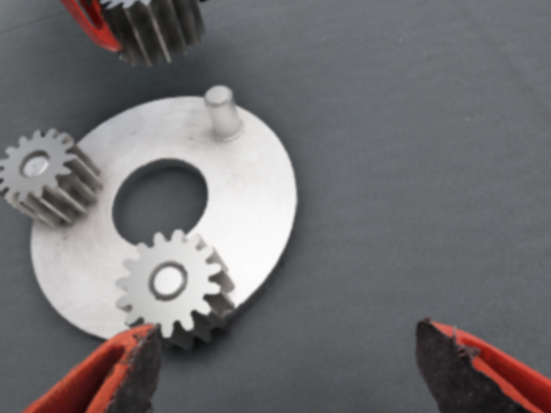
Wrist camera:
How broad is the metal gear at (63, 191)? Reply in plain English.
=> Close to 4.6 cm.
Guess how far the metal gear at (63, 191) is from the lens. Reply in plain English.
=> The metal gear at (63, 191) sits about 17.9 cm away.
